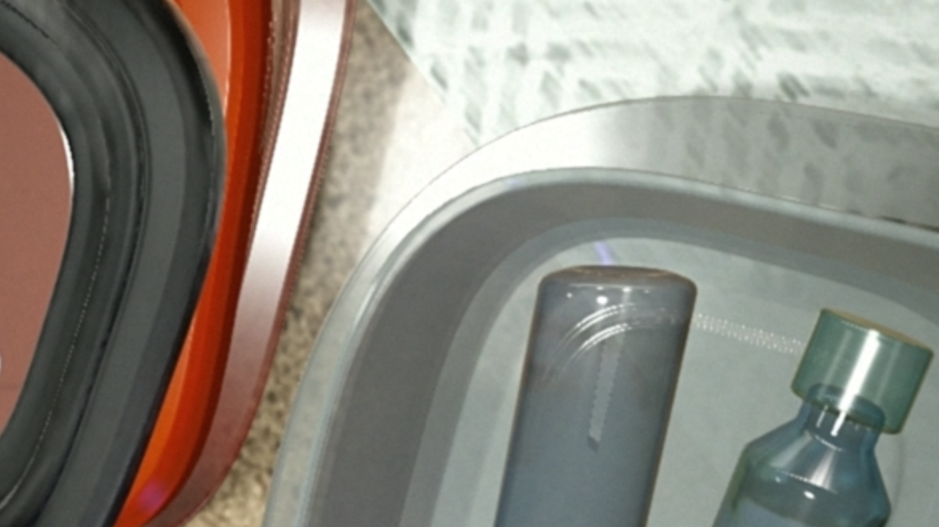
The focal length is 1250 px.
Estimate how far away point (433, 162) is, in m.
0.300
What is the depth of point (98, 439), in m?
0.268
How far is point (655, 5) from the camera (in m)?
0.278
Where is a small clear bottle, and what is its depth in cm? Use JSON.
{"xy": [583, 371], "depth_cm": 26.6}
